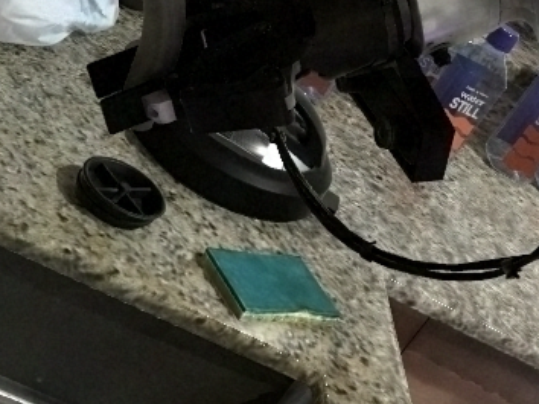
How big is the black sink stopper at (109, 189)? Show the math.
Real size ≈ 8.2 cm
Opposite edges: (77, 173), (161, 215)
Apparent size = √((161 − 77)² + (215 − 173)²) = 94 px
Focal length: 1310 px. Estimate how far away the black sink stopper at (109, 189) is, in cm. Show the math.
Distance = focal length × real size ÷ apparent size = 1310 × 8.2 ÷ 94 = 114.3 cm
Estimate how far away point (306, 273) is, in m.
1.188
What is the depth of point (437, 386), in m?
1.371
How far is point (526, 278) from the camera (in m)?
1.442
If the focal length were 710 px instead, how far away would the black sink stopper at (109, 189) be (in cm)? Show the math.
Distance = focal length × real size ÷ apparent size = 710 × 8.2 ÷ 94 = 61.9 cm
